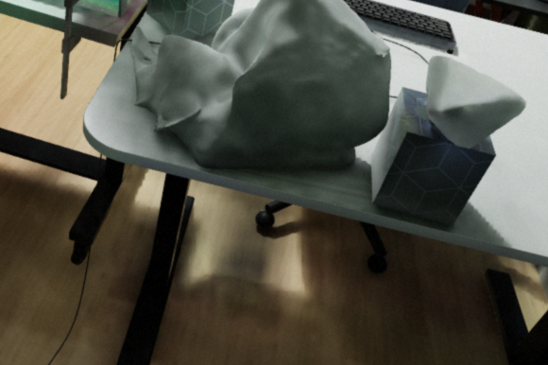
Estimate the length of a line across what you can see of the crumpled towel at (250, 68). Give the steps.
True size ≈ 38.1 cm
Edges: (135, 73), (391, 64)
Apparent size = √((391 − 135)² + (73 − 64)²) = 256 px
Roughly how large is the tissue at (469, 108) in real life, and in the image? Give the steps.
True size ≈ 11.3 cm
Edges: (426, 83), (501, 127)
Apparent size = √((501 − 426)² + (127 − 83)²) = 87 px
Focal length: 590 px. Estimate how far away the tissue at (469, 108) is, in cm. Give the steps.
Depth = focal length × true size ÷ apparent size = 590 × 11.3 ÷ 87 = 76.6 cm
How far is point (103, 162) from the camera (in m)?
1.655
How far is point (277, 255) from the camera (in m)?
1.650
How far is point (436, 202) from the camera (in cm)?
78.4
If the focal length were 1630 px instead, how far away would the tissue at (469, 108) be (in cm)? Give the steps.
Depth = focal length × true size ÷ apparent size = 1630 × 11.3 ÷ 87 = 211.7 cm
